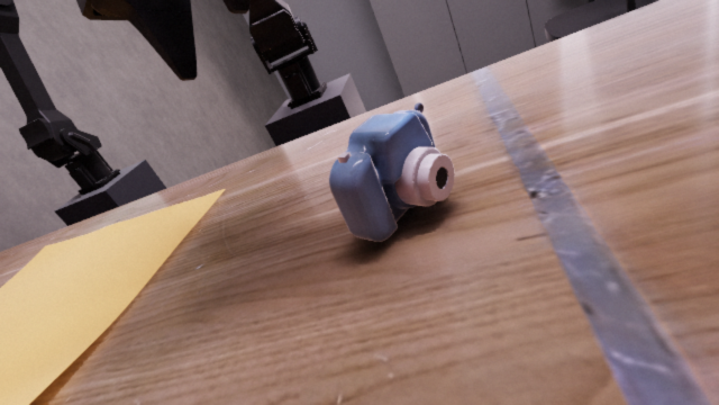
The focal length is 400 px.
(1) How far into the scene is the yellow sheet seen at (34, 323), counting from the camera? Tell me briefly.
Solution: 34.3 centimetres from the camera.
(2) How far into the scene is the spot at pixel (114, 153), counting from the camera? Tell me briefly.
Solution: 148.9 centimetres from the camera.
(3) How far into the scene is the spot at pixel (144, 362), counting from the camera? Tell me briefly.
Solution: 23.1 centimetres from the camera.
(4) How far into the scene is the spot at pixel (116, 96), counting from the camera? Tell me briefly.
Solution: 158.2 centimetres from the camera.
(5) How far into the scene is the spot at pixel (74, 325), counting from the camera? Tell me briefly.
Solution: 30.6 centimetres from the camera.
